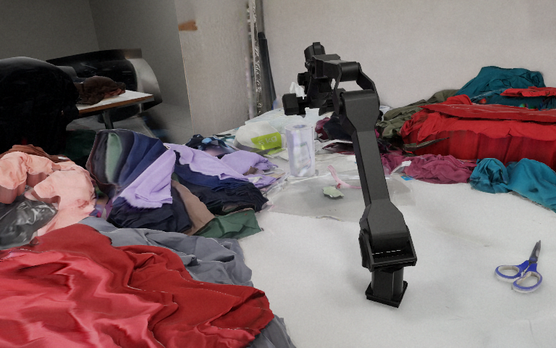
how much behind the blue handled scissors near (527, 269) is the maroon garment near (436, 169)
43.3 cm

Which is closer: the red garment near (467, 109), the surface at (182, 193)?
the surface at (182, 193)

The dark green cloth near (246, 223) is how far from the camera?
102.2 cm

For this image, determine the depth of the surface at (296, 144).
128.6 cm

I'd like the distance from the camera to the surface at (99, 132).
113.1 cm

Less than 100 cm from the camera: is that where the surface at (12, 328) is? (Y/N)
Y

